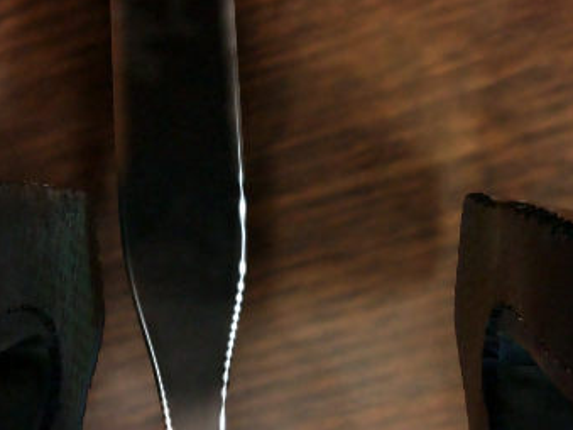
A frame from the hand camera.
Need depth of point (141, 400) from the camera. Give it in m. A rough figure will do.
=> 0.09 m
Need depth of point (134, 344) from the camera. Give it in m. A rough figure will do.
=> 0.09 m
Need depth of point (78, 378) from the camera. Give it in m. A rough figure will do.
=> 0.08 m
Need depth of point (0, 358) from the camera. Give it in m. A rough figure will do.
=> 0.07 m
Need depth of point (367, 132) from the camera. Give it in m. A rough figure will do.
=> 0.08 m
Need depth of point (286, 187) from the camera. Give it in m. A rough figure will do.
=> 0.08 m
